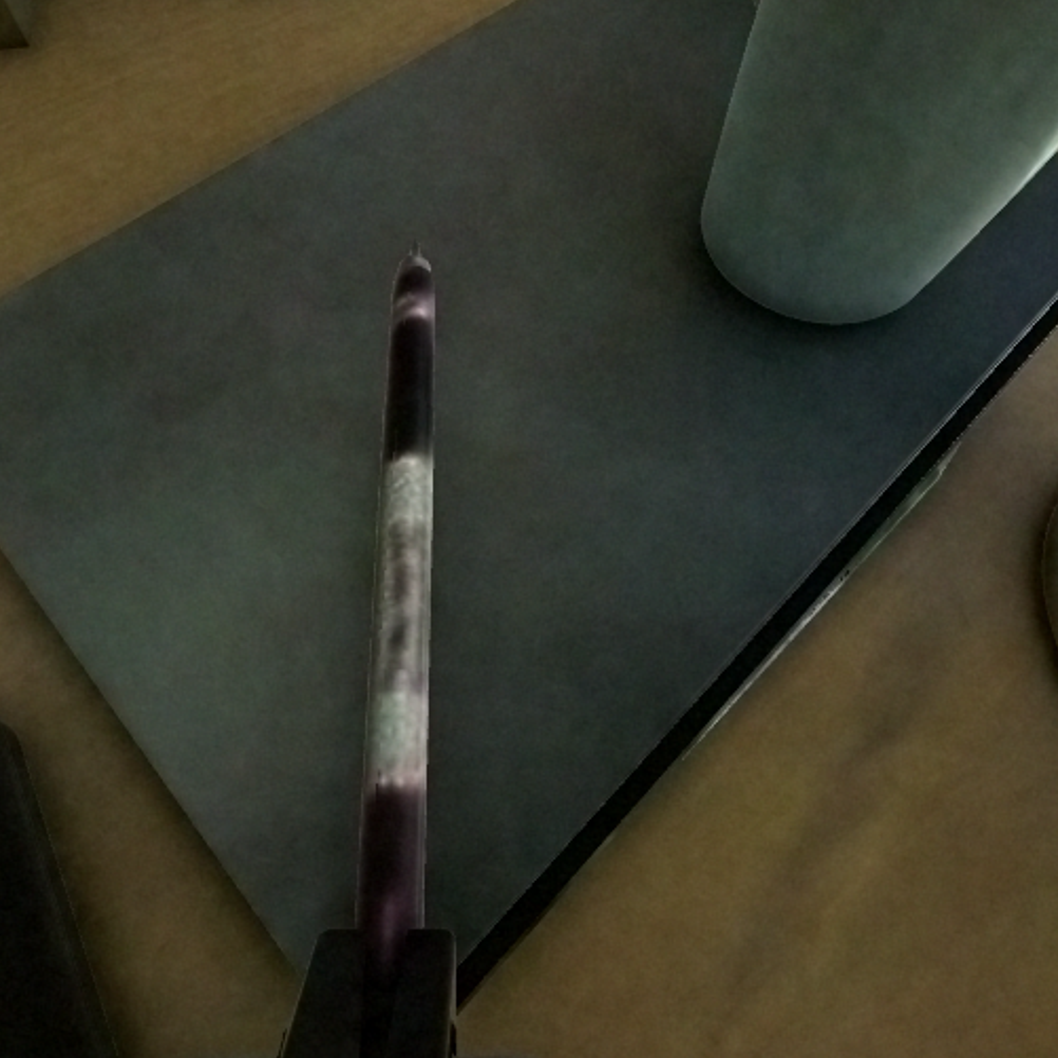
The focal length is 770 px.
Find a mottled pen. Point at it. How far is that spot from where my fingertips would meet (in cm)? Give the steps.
Where the fingertips would meet: pixel (386, 1006), depth ≈ 11.5 cm
Mottled pen: pixel (379, 915), depth ≈ 11.5 cm
Forward = object depth - fingertip depth = 11.5 - 11.5 = 0.0 cm
Right of the fingertips ≈ -0.1 cm
Down from the fingertips ≈ -1.4 cm
Total distance = √(forward² + right² + down²) = √(0.0² + (-0.1)² + (-1.4)²) = 1.4 cm
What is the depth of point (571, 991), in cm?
17.3
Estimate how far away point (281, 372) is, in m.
0.226
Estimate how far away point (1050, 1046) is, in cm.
16.8
